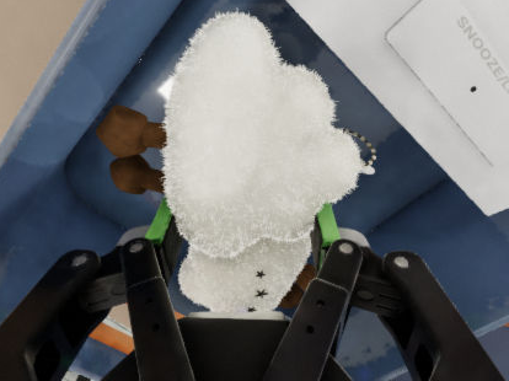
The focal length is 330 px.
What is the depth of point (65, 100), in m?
0.11
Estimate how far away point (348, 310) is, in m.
0.12
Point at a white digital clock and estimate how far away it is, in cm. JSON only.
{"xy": [501, 111], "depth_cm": 11.0}
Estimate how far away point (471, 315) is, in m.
0.15
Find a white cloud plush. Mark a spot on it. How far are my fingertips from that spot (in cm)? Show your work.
Where the fingertips would meet: pixel (248, 198), depth ≈ 17.0 cm
White cloud plush: pixel (224, 176), depth ≈ 11.9 cm
Forward = object depth - fingertip depth = 11.9 - 17.0 = -5.1 cm
Right of the fingertips ≈ -0.7 cm
Down from the fingertips ≈ -1.4 cm
Distance = √(forward² + right² + down²) = √((-5.1)² + (-0.7)² + (-1.4)²) = 5.3 cm
